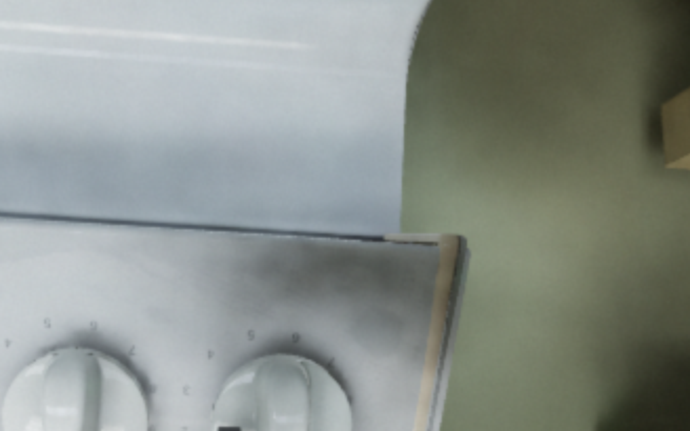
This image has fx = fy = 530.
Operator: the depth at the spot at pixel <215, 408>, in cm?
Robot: 16.5
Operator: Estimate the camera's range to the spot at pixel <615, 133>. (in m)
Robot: 0.468
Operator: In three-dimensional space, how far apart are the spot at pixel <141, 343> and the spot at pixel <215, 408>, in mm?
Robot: 34
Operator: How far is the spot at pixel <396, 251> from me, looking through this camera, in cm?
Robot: 18.9
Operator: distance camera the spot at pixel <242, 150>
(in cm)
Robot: 24.6
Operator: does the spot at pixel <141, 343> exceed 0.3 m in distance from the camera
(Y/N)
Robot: N
